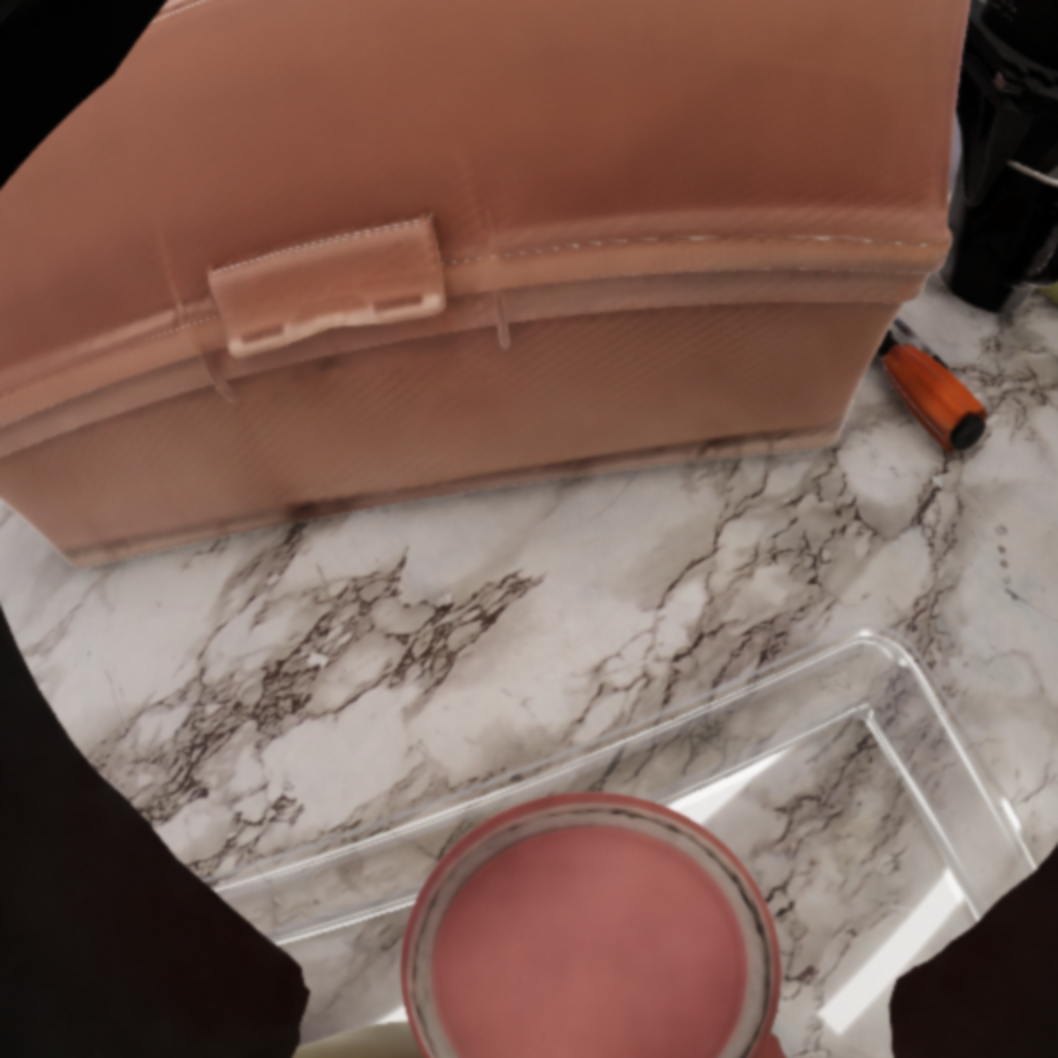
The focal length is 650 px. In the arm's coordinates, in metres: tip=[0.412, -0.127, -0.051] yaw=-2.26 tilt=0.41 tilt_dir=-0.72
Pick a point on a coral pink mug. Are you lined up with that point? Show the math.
Coral pink mug: at (527, 945)
Going straight down, the gripper lands at: (599, 979)
Gap right in the image ≈ -0.011 m
Gap up in the image ≈ 0.005 m
Image right, in the arm's axes = (cos(yaw), sin(yaw)) = (cos(-2.26), sin(-2.26)) = (-0.636, -0.772)
Image up, in the arm's axes = (-sin(yaw), cos(yaw)) = (0.772, -0.636)
Move = gap right * image right + gap up * image up = -0.011 * (-0.636, -0.772) + 0.005 * (0.772, -0.636) = (0.011, 0.005) m
Goal = tip + move = (0.412, -0.127) + (0.011, 0.005) = (0.423, -0.122) m
Length of the move = sqrt(0.011^2 + 0.005^2) = 0.012 m
Lined up (within 0.02 m)? 0.012 < 0.02, so yes
